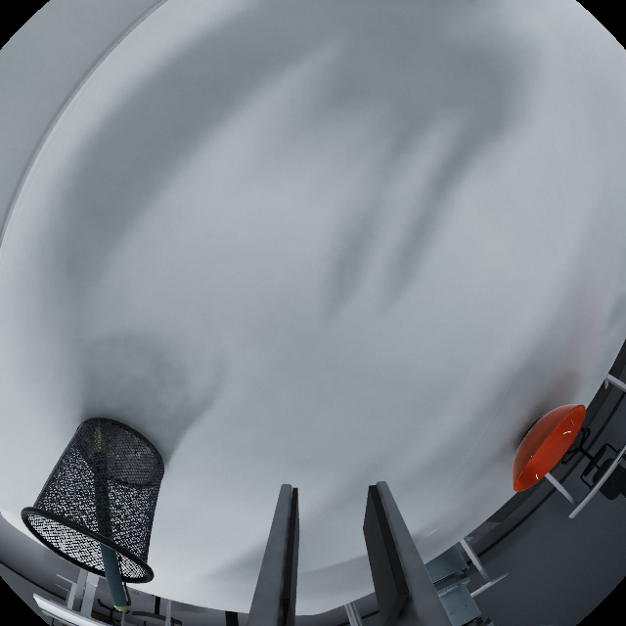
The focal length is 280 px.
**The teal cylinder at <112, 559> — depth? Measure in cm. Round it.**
10 centimetres

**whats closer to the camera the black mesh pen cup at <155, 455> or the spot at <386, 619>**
the spot at <386, 619>

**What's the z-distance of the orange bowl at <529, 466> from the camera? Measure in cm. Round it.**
30 centimetres

